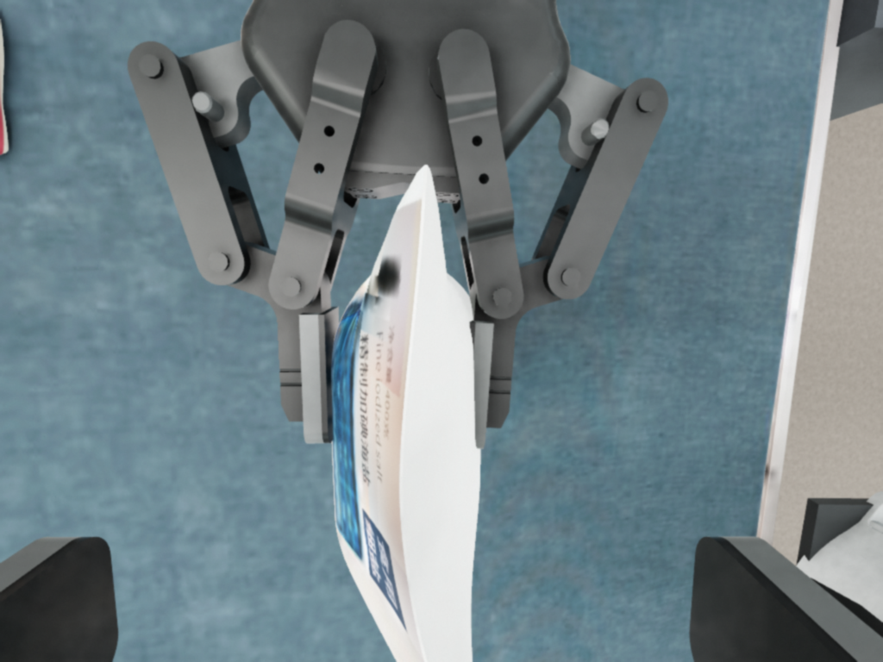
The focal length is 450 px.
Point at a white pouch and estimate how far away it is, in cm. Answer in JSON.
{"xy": [430, 535], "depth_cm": 8.9}
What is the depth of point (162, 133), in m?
0.11
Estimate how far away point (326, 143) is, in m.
0.11
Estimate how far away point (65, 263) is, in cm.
29.9
